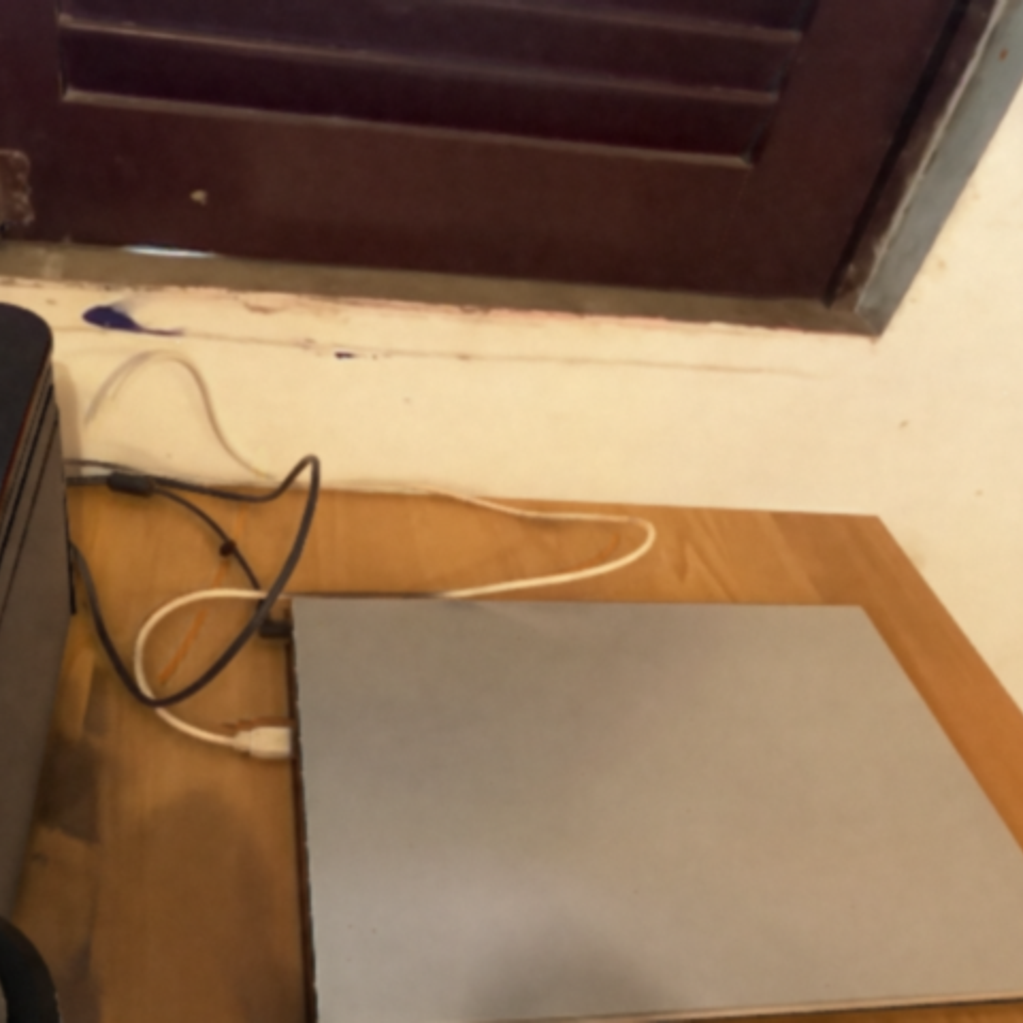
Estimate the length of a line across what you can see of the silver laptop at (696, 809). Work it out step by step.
Physical size ≈ 36.3 cm
Endpoints: (304, 809), (994, 809)
Size in pixels = 994 − 304 = 690 px
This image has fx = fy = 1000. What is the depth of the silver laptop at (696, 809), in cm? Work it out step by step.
Depth = focal length × physical size / size in pixels = 1000 × 36.3 / 690 = 52.6 cm
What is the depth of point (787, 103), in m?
0.597
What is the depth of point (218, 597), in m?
0.599
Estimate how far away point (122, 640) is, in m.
0.563
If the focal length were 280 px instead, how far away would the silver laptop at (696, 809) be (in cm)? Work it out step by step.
Depth = focal length × physical size / size in pixels = 280 × 36.3 / 690 = 14.7 cm
